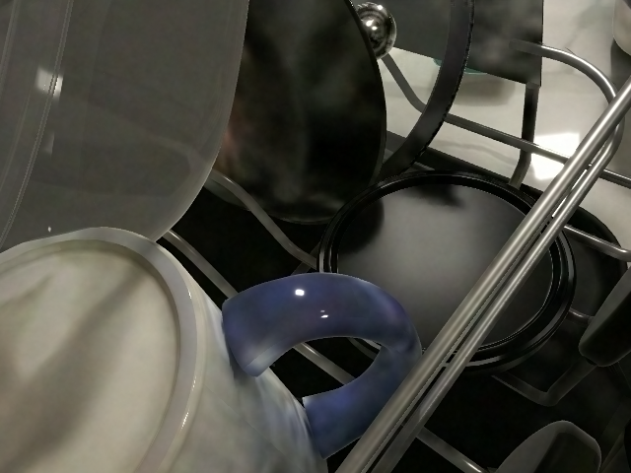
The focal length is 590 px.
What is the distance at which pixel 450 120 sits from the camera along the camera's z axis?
26.0cm

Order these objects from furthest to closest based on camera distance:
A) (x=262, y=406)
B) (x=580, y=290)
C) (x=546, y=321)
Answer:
(x=580, y=290)
(x=546, y=321)
(x=262, y=406)

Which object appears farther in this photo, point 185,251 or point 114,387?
point 185,251

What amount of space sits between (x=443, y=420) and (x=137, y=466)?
0.533ft

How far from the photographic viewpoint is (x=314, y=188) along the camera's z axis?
0.227 m

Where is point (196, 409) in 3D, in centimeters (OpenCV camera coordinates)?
(-2.2, 3.1, 10.6)

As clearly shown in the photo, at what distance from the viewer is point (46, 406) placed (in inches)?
4.57

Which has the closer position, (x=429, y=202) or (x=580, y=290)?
(x=429, y=202)

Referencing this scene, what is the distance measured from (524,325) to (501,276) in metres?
0.055

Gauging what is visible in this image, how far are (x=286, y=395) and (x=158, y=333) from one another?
0.059 meters

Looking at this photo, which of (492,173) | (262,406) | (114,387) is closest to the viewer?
(114,387)

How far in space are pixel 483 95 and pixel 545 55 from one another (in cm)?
12.8

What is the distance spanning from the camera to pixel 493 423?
23.3cm

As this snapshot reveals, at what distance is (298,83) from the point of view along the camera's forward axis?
19.7 centimetres

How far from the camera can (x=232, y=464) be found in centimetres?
12.0

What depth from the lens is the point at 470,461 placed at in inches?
6.98

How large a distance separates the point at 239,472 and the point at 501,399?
147 mm

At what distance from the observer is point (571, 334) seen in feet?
0.802

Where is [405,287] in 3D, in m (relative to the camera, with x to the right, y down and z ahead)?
(0.030, 0.017, 0.195)

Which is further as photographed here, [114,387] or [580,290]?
[580,290]

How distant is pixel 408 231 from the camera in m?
0.211

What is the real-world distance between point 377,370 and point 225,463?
6.4cm

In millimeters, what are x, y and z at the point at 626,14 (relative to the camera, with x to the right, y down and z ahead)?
(164, -117, 309)
